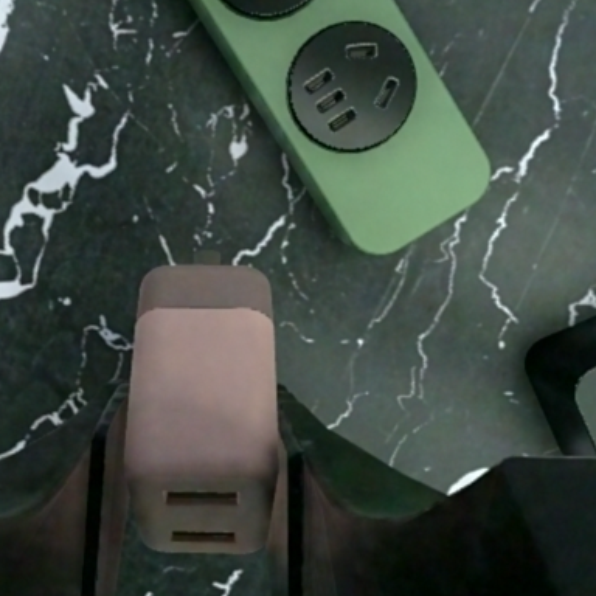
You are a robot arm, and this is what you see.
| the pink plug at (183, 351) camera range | 10.6 centimetres. |
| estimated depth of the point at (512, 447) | 23.2 centimetres. |
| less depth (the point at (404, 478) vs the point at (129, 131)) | The point at (404, 478). |
